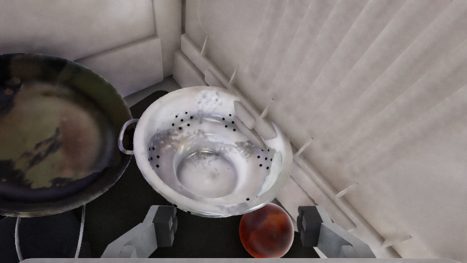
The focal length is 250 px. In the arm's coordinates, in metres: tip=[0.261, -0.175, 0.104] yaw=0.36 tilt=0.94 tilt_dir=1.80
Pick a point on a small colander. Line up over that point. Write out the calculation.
Small colander: at (208, 142)
Going straight down, the gripper lands at: (227, 224)
Error right in the picture ≈ -0.020 m
Error up in the picture ≈ 0.061 m
Picture right, in the arm's axes = (cos(yaw), sin(yaw)) = (cos(0.36), sin(0.36)) = (0.936, 0.352)
Picture up, in the arm's axes = (-sin(yaw), cos(yaw)) = (-0.352, 0.936)
Move = error right * picture right + error up * picture up = -0.020 * (0.936, 0.352) + 0.061 * (-0.352, 0.936) = (-0.040, 0.050) m
New position = tip + move = (0.261, -0.175) + (-0.040, 0.050) = (0.221, -0.125) m
Distance to move = sqrt((-0.040)^2 + 0.050^2) = 0.064 m
Already lined up (within 0.02 m)? 0.064 >= 0.02, so no
